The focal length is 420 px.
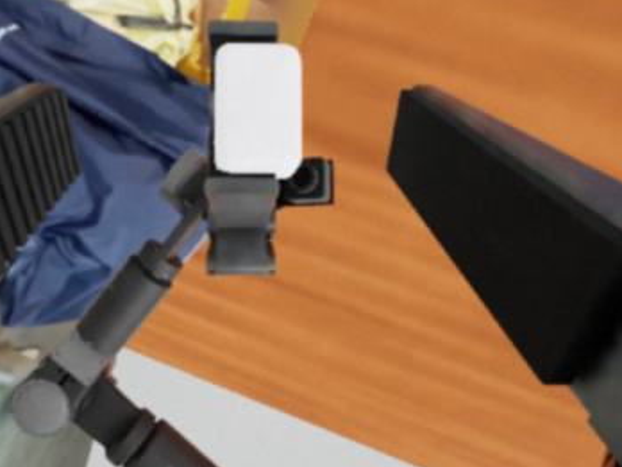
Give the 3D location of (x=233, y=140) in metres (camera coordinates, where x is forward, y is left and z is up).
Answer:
(0.116, 0.025, 0.028)

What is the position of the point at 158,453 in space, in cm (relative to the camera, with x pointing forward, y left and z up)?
(51.4, 20.2, -27.2)

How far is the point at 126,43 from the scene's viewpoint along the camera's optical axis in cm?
65.2

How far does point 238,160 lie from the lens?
11.6 centimetres

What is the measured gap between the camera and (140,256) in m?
0.435

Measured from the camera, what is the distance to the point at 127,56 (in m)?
0.655

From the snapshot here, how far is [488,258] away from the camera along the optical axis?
65 millimetres

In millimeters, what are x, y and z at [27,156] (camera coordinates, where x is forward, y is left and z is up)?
(67, 52, 14)

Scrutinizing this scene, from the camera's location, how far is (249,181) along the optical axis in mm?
119

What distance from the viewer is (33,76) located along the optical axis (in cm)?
49.3

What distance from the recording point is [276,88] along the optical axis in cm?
12.0

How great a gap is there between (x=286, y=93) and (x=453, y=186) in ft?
0.214

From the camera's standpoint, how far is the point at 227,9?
82.5 cm

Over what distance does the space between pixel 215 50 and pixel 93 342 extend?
433 millimetres
